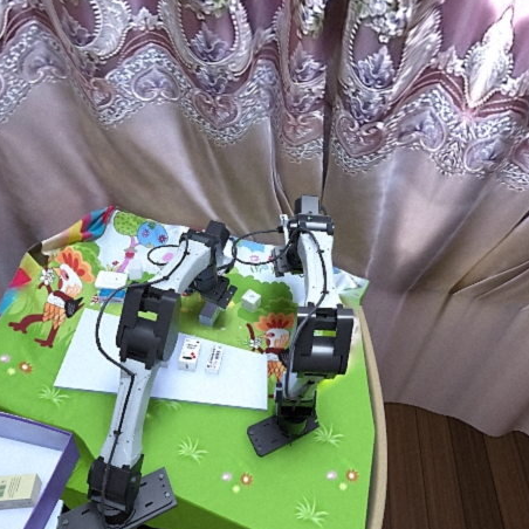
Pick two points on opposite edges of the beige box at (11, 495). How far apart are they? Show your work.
Actual size ≈ 6.8 cm
Edge pixels: (10, 475), (13, 509)
Apparent size = √((13 − 10)² + (509 − 475)²) = 34 px
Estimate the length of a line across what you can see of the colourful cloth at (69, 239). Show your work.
Actual size ≈ 15.8 cm
Edge pixels: (43, 255), (88, 228)
Apparent size = √((88 − 43)² + (255 − 228)²) = 52 px
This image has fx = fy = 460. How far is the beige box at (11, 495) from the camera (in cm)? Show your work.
Depth = focal length × actual size ÷ apparent size = 460 × 6.8 ÷ 34 = 92.0 cm
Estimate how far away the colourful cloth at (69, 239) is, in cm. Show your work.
Depth = focal length × actual size ÷ apparent size = 460 × 15.8 ÷ 52 = 139.8 cm
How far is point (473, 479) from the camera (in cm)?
155.7
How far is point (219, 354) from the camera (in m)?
1.144
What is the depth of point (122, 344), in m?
0.794
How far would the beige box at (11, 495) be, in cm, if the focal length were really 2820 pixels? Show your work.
Depth = focal length × actual size ÷ apparent size = 2820 × 6.8 ÷ 34 = 564.0 cm
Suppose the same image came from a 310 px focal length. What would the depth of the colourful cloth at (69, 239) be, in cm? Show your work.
Depth = focal length × actual size ÷ apparent size = 310 × 15.8 ÷ 52 = 94.2 cm
